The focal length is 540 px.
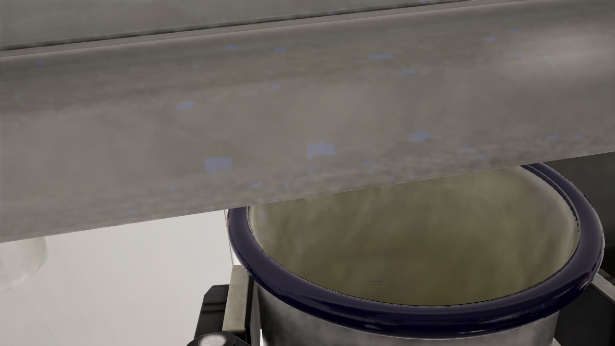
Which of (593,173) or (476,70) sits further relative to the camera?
(593,173)

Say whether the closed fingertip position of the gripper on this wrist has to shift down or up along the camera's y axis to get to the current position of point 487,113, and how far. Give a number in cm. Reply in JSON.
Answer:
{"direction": "up", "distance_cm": 4.0}

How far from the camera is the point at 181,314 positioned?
0.764 meters

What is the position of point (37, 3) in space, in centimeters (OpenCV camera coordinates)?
(-4.6, -2.9, 9.2)

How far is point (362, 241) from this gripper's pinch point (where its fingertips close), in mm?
26

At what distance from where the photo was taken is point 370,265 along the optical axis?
0.197 m

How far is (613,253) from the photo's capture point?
44.9cm

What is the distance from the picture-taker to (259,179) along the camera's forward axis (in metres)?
0.089

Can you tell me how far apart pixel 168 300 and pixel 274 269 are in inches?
26.94

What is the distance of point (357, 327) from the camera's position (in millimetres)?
102

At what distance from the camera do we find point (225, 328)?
4.61 inches

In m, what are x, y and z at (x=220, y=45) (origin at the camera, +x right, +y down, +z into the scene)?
(-0.014, -0.020, 0.085)

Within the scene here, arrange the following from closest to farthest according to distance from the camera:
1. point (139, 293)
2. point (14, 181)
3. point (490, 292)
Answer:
point (14, 181), point (490, 292), point (139, 293)

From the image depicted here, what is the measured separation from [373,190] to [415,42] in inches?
3.93

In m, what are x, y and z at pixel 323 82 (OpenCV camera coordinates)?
(0.002, -0.014, 0.085)

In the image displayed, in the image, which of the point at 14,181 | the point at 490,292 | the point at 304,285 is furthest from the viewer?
the point at 490,292

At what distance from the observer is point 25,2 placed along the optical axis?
92 millimetres

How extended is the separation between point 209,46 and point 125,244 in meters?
0.677

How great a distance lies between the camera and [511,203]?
0.527ft

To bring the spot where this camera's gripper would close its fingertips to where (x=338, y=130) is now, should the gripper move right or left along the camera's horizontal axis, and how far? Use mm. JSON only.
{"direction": "left", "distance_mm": 20}

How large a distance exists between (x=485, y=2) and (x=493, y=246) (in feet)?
0.307

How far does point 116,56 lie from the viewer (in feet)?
0.271

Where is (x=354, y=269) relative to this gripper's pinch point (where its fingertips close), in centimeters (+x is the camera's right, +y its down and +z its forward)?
(-0.8, 0.5, 3.0)

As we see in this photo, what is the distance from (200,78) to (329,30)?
2.2cm

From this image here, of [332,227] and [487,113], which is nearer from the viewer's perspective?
[487,113]

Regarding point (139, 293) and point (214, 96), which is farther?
point (139, 293)
